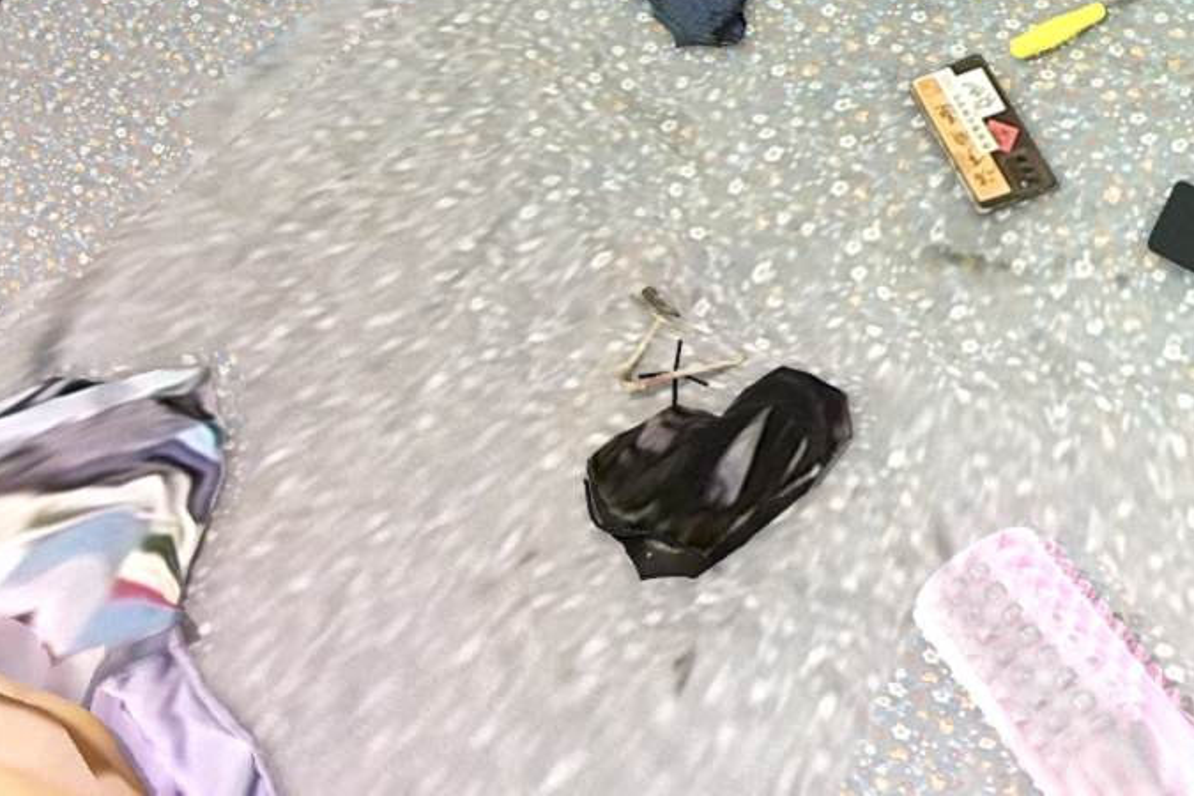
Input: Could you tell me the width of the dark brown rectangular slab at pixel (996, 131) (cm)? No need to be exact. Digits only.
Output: 8
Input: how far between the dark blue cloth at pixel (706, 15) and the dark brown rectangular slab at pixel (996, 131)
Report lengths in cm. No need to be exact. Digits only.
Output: 30
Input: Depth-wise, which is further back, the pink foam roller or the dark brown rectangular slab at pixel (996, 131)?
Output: dark brown rectangular slab
